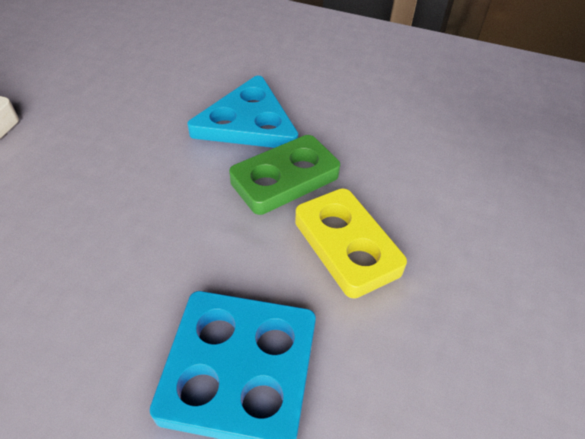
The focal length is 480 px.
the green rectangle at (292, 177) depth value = 205 mm
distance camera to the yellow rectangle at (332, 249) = 181 mm
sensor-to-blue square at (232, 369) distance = 150 mm
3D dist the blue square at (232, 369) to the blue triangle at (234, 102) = 137 mm
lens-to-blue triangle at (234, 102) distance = 237 mm
